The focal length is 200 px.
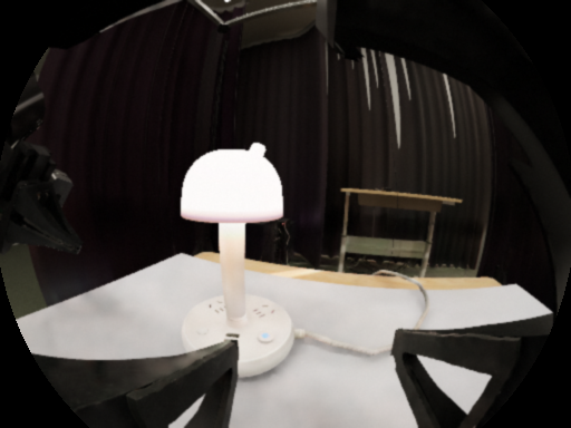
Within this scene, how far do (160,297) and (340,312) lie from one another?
10.56 inches

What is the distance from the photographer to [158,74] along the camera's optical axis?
1054mm

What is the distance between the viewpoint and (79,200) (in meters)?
0.694

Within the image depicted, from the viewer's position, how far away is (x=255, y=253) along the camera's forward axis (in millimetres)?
1693

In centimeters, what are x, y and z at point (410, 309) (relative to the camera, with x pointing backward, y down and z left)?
(-23.4, 14.2, -18.7)

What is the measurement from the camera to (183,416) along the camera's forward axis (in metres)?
0.081

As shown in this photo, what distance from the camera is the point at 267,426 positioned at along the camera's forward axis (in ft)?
0.284

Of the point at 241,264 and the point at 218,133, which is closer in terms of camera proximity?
the point at 241,264

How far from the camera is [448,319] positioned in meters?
0.189

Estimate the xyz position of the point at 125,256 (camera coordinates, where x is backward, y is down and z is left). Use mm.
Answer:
(-986, 279, 1039)

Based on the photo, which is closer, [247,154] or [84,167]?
[247,154]

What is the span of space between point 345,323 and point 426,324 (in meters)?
0.117

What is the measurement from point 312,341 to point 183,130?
174.2 cm

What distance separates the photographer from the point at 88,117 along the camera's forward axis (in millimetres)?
645

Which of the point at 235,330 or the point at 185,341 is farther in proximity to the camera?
the point at 235,330

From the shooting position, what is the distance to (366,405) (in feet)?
0.330

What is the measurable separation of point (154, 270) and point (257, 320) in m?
0.270
